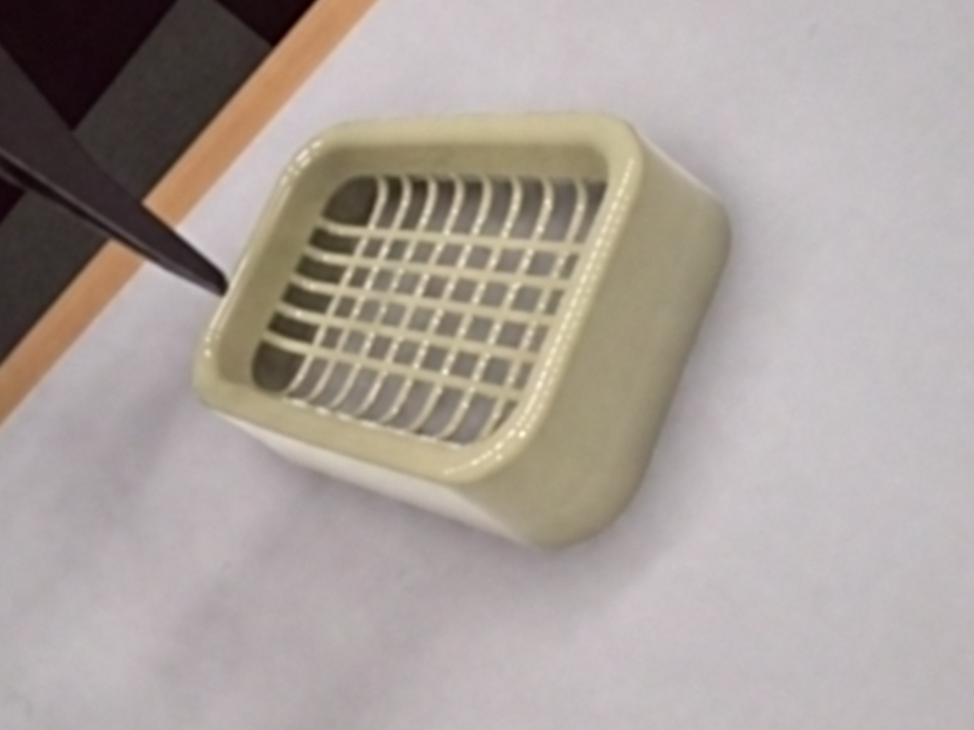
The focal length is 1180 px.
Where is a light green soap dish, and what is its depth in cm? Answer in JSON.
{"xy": [603, 342], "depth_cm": 22.6}
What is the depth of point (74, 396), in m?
0.42
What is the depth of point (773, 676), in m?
0.20
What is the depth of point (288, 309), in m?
0.32
